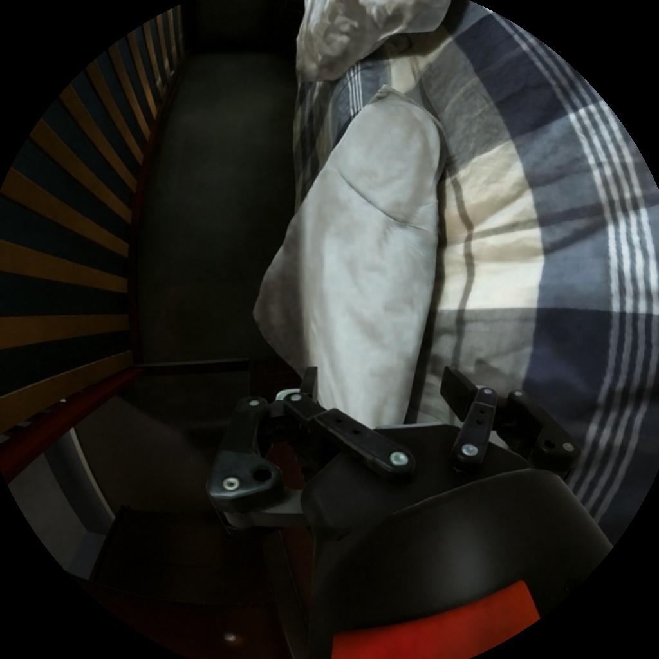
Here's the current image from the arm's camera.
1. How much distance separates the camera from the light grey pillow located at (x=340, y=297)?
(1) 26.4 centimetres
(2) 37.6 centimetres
(1) 26.4 centimetres
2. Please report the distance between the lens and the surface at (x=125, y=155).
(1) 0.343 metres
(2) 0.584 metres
(2) 0.584 metres
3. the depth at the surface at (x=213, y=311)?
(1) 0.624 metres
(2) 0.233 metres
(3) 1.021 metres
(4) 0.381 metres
(3) 1.021 metres
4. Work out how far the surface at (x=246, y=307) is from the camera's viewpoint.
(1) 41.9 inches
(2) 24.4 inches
(1) 41.9 inches
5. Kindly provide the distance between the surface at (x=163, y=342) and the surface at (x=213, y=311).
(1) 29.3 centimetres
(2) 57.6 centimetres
(1) 29.3 centimetres
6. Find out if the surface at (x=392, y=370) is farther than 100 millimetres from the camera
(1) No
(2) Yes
(2) Yes
